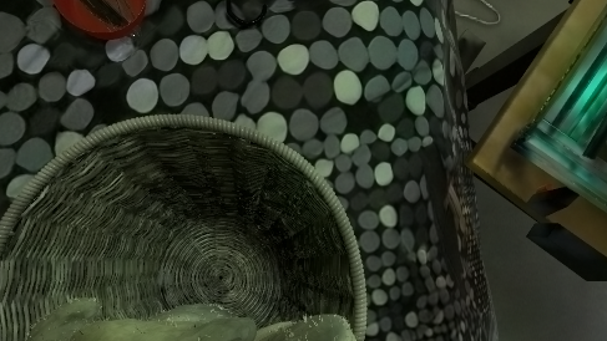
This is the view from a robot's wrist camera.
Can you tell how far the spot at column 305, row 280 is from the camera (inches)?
roughly 16 inches

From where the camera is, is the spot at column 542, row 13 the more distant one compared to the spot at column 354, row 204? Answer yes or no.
yes

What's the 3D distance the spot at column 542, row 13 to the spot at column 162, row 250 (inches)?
roughly 63 inches

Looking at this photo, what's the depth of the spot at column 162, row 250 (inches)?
roughly 21 inches

